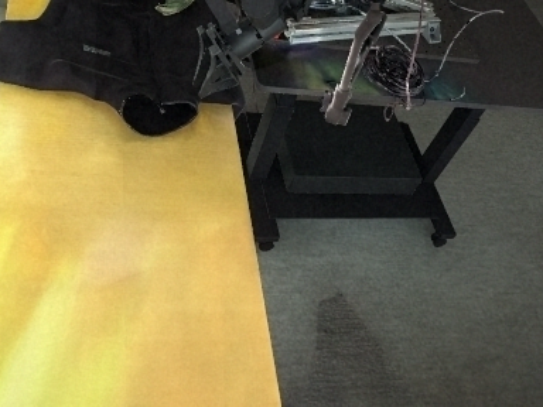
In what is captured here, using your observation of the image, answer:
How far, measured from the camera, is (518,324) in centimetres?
203.8

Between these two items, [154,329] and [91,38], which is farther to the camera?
[91,38]

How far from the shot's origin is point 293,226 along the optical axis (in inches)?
80.20

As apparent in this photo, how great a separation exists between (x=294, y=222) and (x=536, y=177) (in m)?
1.207

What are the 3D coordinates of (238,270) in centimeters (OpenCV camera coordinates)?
(-5.7, 11.6, 104.0)

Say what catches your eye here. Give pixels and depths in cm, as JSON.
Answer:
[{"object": "coiled black cable", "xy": [396, 86], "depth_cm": 140.2}]

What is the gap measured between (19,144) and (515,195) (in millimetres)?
2007

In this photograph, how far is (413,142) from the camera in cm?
232.7

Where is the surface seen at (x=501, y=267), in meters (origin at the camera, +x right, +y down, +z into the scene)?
(0.850, 0.238, 2.180)

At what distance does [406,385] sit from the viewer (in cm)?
178.2

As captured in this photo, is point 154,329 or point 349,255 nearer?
point 154,329

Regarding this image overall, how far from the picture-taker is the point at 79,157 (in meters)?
1.098

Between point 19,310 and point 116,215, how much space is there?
0.740 feet

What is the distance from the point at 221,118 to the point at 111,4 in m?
0.366

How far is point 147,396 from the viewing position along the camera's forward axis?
870 millimetres

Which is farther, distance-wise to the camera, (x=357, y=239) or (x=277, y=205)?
(x=357, y=239)

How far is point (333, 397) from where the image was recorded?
1696 mm

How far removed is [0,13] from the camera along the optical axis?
89.42 inches
